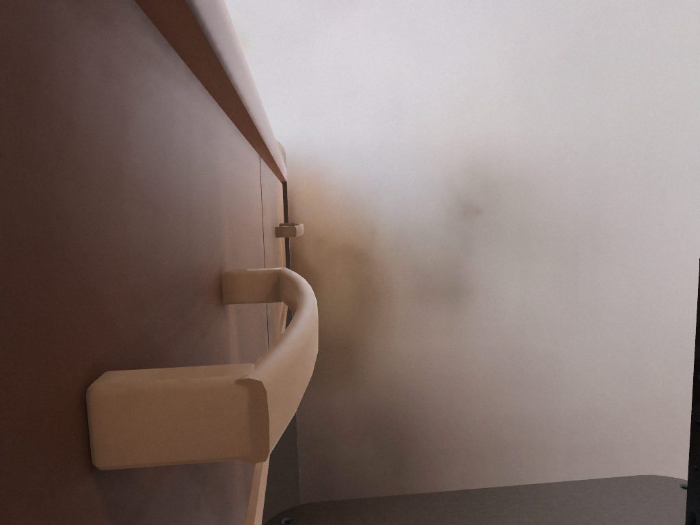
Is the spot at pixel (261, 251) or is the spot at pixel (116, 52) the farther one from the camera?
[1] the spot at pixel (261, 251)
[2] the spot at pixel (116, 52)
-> 1
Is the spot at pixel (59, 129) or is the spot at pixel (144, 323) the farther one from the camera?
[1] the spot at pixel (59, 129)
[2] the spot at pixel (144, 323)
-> 2
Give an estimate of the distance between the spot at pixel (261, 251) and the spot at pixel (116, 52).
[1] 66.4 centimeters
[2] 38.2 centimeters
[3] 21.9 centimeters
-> 3
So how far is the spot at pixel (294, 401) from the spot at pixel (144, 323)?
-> 2.5 centimeters
